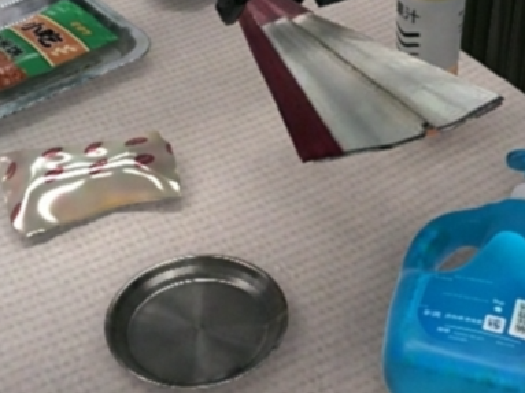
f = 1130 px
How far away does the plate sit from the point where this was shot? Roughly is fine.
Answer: Around 89 centimeters.
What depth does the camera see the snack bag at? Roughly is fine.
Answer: 115 centimeters, roughly.
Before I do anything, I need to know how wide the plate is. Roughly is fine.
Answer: Around 14 centimeters across.
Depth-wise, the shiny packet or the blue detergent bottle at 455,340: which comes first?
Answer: The blue detergent bottle sits closer.
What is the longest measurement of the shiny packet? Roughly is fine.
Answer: Somewhere around 15 centimeters.
